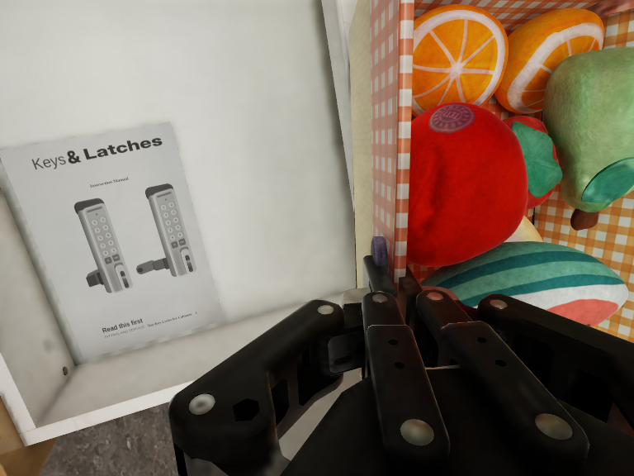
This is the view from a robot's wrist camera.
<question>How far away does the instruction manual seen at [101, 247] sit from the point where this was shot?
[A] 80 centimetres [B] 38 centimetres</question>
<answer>B</answer>
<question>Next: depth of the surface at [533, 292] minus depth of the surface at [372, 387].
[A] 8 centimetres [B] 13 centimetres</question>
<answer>A</answer>
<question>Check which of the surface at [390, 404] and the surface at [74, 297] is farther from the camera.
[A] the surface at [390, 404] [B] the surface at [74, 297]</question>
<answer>B</answer>
